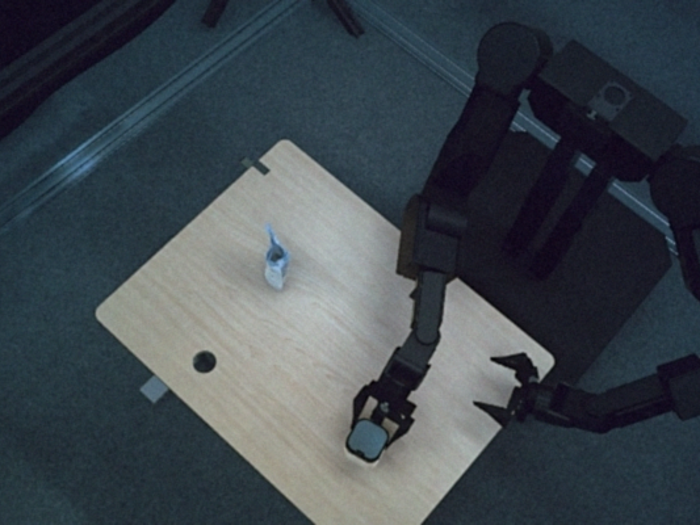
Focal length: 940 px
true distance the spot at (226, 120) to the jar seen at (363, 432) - 4.6 feet
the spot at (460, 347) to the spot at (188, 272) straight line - 2.0 feet
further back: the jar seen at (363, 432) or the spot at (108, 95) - The spot at (108, 95)
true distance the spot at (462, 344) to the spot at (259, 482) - 2.6 feet
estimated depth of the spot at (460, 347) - 6.6 feet
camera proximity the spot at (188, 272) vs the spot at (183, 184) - The spot at (188, 272)
